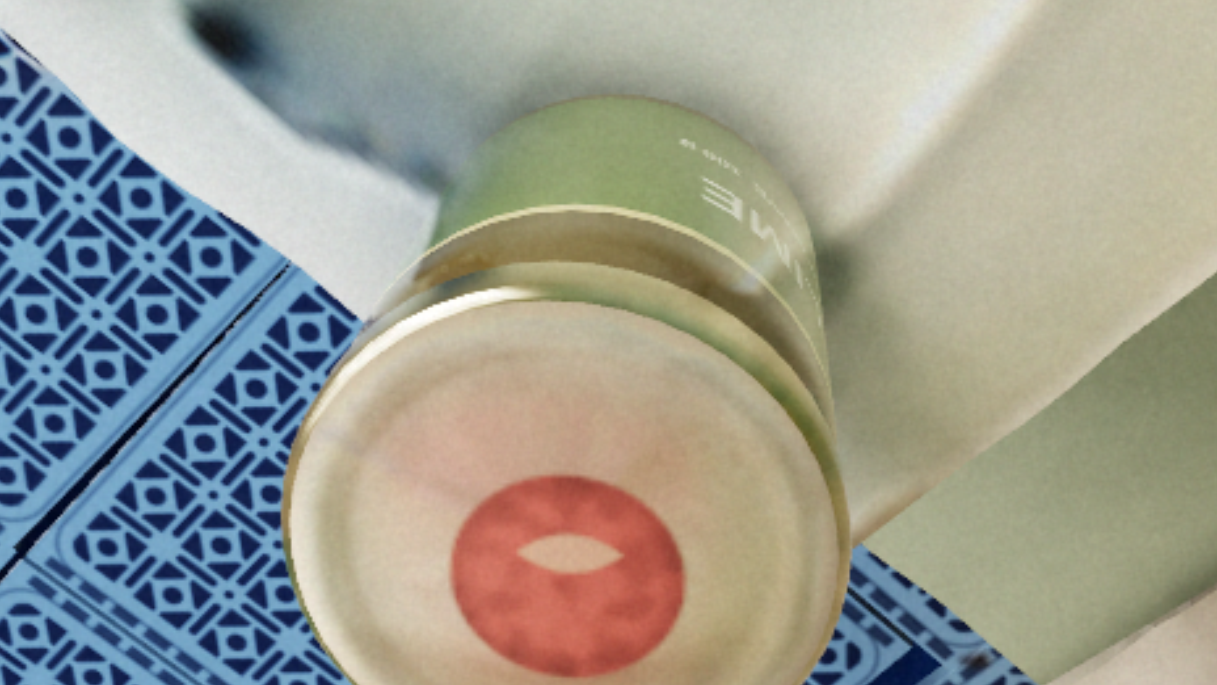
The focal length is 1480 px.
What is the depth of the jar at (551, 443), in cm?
12.3
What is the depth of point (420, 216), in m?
0.185
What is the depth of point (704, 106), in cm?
17.7
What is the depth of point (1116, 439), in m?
0.352
